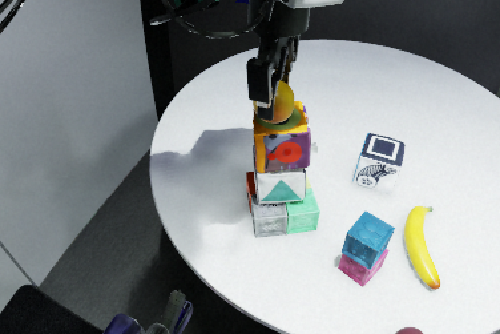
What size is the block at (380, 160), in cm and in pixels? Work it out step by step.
True span ≈ 10.6 cm
Edges: (371, 188), (388, 137)
Apparent span = sqrt((388 - 371)^2 + (188 - 137)^2) = 54 px
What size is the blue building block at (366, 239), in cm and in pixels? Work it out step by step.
True span ≈ 7.5 cm
Edges: (353, 260), (380, 218)
Apparent span = sqrt((380 - 353)^2 + (260 - 218)^2) = 50 px
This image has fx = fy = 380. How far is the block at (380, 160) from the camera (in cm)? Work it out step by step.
Distance = focal length * true span / apparent span = 380 * 10.6 / 54 = 74.6 cm
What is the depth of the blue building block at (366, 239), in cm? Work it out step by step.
Distance = focal length * true span / apparent span = 380 * 7.5 / 50 = 57.0 cm
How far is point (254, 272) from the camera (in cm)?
58.9
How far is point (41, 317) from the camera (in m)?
0.35
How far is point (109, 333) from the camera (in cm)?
30.9
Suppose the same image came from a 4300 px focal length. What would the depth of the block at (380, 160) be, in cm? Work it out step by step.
Distance = focal length * true span / apparent span = 4300 * 10.6 / 54 = 844.1 cm
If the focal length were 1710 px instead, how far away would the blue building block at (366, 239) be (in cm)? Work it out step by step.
Distance = focal length * true span / apparent span = 1710 * 7.5 / 50 = 256.5 cm
